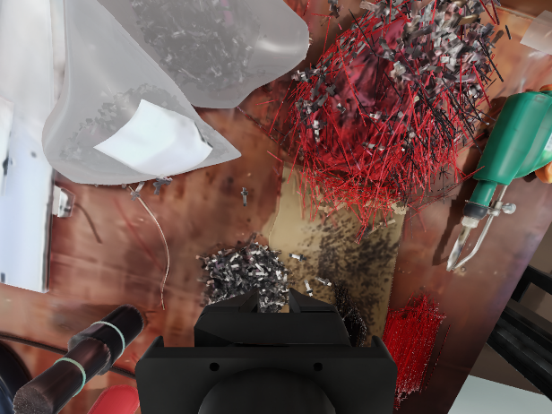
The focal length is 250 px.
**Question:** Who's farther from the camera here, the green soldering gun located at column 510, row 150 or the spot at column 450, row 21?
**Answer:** The green soldering gun located at column 510, row 150.

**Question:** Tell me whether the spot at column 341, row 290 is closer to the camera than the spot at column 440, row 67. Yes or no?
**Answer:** No.

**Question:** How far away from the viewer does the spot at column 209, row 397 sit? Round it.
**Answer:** 0.09 meters.

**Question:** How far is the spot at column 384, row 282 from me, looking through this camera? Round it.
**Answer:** 0.28 meters.

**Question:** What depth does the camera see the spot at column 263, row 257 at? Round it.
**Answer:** 0.27 meters.

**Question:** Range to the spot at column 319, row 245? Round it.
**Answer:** 0.28 meters.

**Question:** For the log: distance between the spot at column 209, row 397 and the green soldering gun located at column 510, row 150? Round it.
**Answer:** 0.31 meters.

